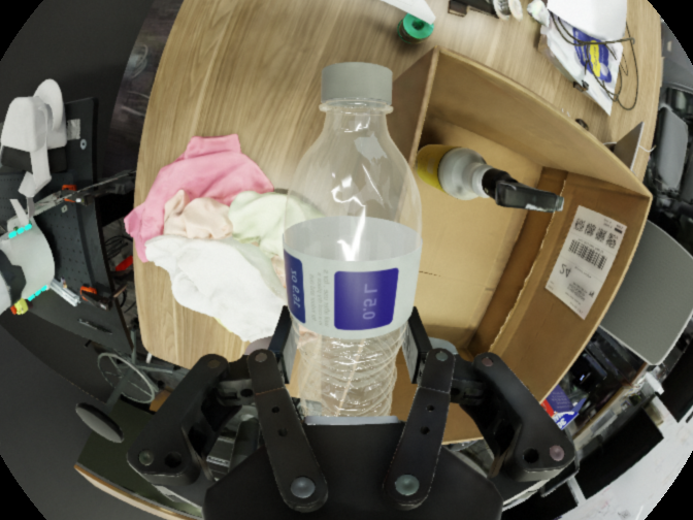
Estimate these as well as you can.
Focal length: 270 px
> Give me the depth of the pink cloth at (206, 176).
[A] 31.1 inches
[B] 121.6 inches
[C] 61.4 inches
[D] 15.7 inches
D
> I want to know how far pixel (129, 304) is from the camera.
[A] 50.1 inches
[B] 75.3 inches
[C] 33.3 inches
A
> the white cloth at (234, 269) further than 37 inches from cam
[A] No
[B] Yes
A
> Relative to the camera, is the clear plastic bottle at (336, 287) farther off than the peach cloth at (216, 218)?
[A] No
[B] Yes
A
